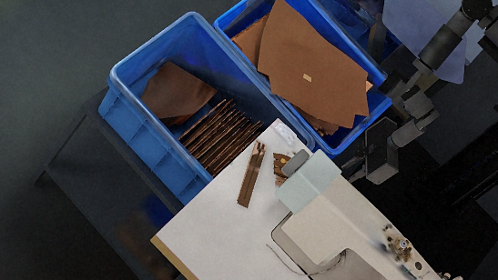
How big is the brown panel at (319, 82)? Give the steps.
Real size ≈ 35.5 cm
Edges: (263, 33), (356, 114)
Size in pixels = √((356 − 263)² + (114 − 33)²) = 123 px
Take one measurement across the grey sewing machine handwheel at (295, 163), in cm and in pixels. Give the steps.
Real size ≈ 7.6 cm
Edges: (285, 174), (306, 152)
Size in pixels = √((306 − 285)² + (174 − 152)²) = 30 px
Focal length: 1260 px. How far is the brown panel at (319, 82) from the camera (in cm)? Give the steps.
Depth = focal length × real size / size in pixels = 1260 × 35.5 / 123 = 363.7 cm
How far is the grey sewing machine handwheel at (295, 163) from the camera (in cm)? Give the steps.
Depth = focal length × real size / size in pixels = 1260 × 7.6 / 30 = 319.2 cm
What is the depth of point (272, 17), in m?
3.638
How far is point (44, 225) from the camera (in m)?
3.764
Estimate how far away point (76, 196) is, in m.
3.703
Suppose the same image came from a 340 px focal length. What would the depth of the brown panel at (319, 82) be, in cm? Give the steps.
Depth = focal length × real size / size in pixels = 340 × 35.5 / 123 = 98.1 cm
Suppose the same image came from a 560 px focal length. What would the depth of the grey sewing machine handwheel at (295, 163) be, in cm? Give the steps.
Depth = focal length × real size / size in pixels = 560 × 7.6 / 30 = 141.9 cm
